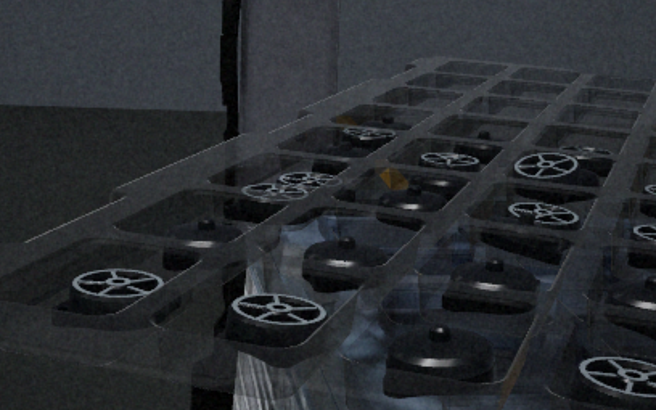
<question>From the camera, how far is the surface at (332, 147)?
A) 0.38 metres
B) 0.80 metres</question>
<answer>A</answer>
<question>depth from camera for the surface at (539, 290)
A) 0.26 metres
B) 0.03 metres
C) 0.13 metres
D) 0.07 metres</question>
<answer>A</answer>
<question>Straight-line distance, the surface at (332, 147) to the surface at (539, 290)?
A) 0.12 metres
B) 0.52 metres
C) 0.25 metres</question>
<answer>A</answer>
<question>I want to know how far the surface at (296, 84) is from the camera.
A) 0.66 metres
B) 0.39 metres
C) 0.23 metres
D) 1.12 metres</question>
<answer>A</answer>
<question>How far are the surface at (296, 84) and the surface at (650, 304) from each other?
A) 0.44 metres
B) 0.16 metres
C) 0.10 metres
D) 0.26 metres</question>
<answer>A</answer>
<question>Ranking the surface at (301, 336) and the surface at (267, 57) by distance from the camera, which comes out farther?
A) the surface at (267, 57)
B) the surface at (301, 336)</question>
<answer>A</answer>
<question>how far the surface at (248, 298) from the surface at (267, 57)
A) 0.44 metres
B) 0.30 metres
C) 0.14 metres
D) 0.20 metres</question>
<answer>A</answer>
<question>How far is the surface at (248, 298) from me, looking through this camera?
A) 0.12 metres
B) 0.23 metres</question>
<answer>B</answer>
